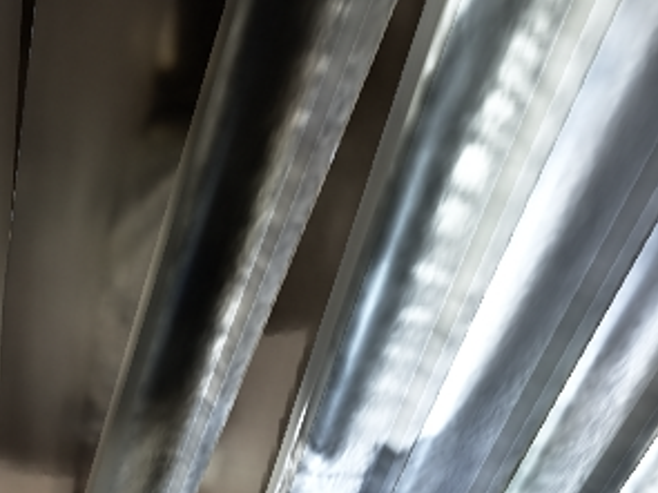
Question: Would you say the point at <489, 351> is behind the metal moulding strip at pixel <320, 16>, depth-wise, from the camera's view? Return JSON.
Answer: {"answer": true}

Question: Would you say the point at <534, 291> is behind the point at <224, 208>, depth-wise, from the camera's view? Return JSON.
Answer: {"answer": true}

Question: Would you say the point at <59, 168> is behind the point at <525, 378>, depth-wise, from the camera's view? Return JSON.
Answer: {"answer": false}

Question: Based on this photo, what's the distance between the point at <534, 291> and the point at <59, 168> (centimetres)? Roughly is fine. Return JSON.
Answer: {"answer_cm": 10}

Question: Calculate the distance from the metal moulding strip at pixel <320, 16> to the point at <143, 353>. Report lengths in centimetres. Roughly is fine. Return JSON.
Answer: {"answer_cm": 7}

